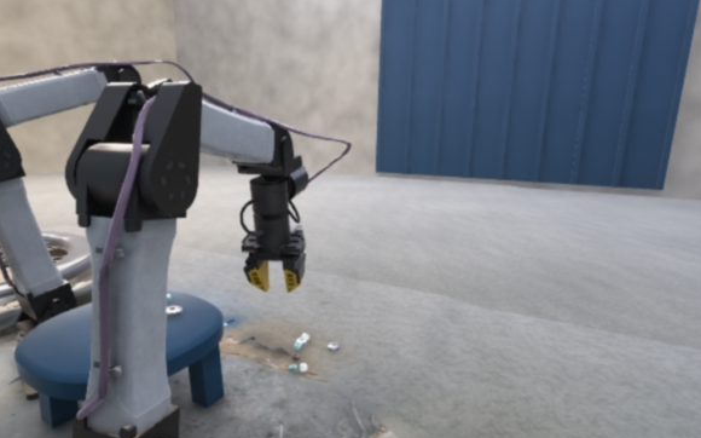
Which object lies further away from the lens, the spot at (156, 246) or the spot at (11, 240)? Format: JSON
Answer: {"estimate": "spot at (11, 240)"}
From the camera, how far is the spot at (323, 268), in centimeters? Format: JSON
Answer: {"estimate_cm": 125.5}
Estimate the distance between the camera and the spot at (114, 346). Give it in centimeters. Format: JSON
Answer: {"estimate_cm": 34.2}
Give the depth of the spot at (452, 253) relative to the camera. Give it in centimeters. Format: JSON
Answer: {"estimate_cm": 144.7}
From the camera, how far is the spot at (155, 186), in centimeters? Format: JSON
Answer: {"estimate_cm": 32.4}
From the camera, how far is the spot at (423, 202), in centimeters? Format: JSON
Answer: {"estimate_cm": 255.0}
